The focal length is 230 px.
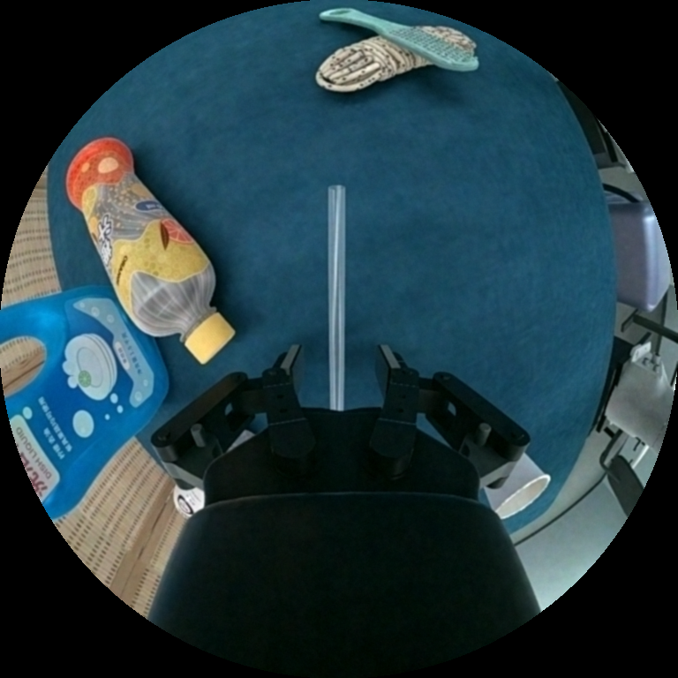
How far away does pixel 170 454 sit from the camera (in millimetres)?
58

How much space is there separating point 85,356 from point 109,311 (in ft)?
0.145

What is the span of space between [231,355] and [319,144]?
6.90 inches

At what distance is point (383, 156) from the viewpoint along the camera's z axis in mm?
128

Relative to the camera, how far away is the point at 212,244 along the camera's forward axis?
0.147m

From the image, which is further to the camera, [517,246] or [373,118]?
[517,246]

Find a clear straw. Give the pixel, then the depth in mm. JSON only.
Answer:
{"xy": [338, 263], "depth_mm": 145}

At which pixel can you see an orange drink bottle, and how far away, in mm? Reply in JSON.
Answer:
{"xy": [169, 282], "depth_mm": 100}

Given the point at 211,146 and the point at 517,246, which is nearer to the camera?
the point at 211,146

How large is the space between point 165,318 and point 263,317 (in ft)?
0.242

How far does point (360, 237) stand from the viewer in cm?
14.9

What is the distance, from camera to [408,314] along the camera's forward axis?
168mm

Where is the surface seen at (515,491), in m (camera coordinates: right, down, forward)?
(0.165, 0.143, 0.142)

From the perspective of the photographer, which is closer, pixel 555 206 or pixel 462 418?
pixel 462 418

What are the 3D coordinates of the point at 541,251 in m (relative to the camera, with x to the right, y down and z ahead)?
(0.185, -0.080, 0.147)

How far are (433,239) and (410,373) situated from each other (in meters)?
0.103

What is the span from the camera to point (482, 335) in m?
0.174

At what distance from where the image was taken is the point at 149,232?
3.70 inches

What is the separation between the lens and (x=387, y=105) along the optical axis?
4.37 inches
